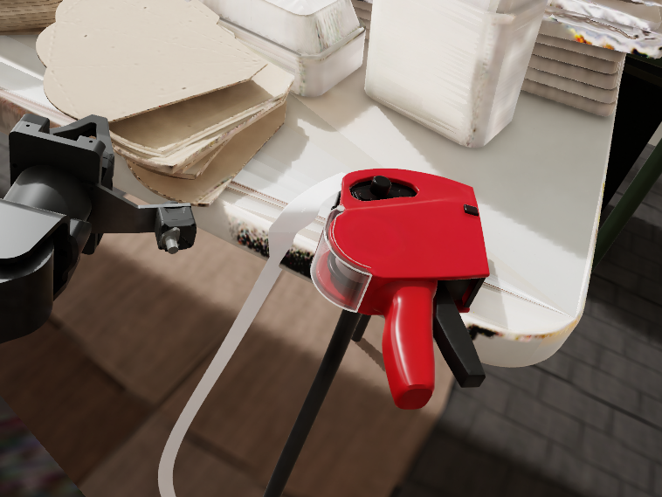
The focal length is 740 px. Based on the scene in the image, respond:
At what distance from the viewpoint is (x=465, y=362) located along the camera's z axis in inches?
21.79

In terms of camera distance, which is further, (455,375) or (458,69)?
(458,69)

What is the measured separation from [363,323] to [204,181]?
905mm

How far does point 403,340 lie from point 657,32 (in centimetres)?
53.3

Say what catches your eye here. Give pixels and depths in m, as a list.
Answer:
- red pricing gun (432, 251): 0.608 m
- beige cardboard sheet (143, 37): 0.692 m

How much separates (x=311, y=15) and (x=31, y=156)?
1.255 ft

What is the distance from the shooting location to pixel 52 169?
494mm

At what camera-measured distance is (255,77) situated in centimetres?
73.6

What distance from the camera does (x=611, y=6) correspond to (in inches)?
33.45

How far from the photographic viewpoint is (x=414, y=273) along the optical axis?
58.5cm

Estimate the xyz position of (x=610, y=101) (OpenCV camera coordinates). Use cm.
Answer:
(33.2, -17.7, 92.4)

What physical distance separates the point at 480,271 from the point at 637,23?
1.375 ft

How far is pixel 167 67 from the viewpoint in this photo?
0.664 m

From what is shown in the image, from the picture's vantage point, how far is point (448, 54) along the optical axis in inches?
30.07

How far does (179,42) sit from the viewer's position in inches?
27.59

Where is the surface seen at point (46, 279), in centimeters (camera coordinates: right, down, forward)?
(-17.7, 2.0, 44.8)

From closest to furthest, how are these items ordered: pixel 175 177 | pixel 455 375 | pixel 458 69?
pixel 455 375 → pixel 175 177 → pixel 458 69

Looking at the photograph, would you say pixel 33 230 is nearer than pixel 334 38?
Yes
